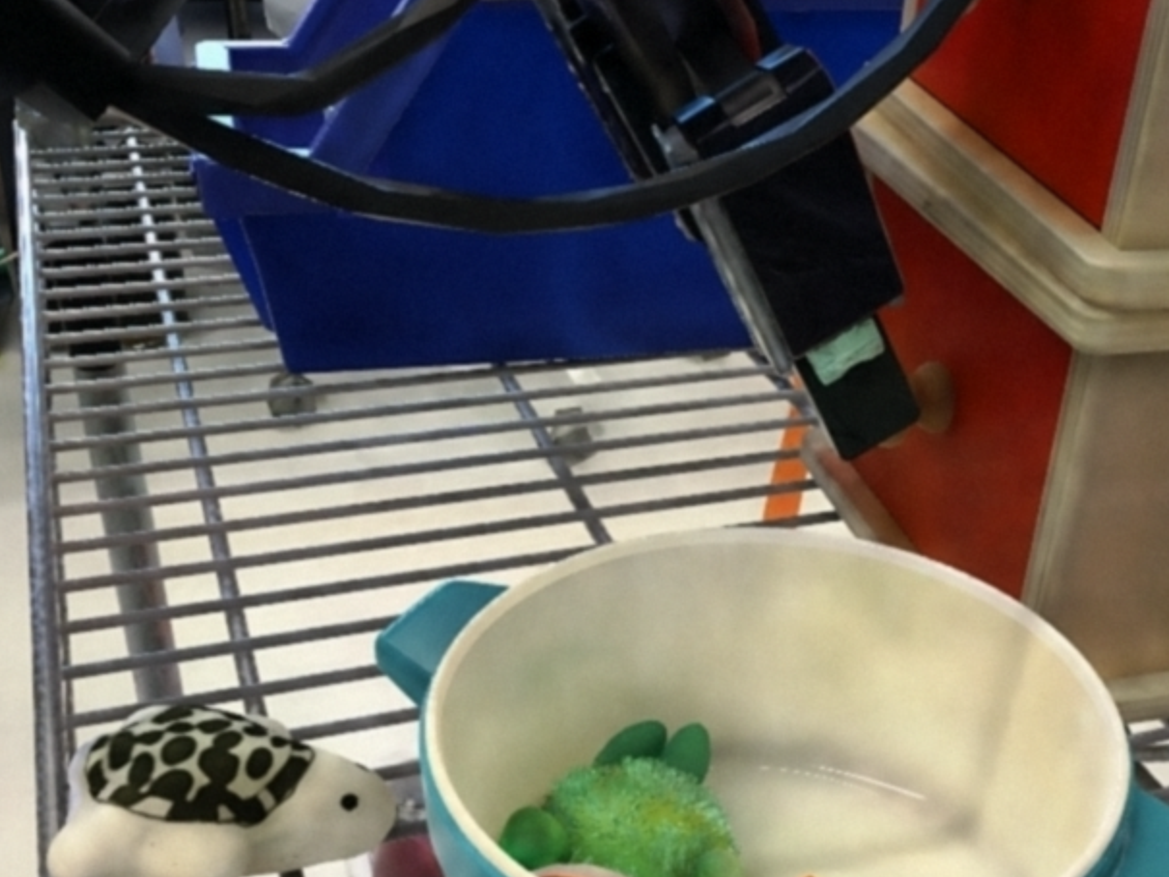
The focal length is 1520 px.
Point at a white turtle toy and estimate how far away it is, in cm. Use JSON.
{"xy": [213, 785], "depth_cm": 30.0}
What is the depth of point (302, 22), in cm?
53.8
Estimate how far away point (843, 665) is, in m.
0.336
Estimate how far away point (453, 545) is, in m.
1.770
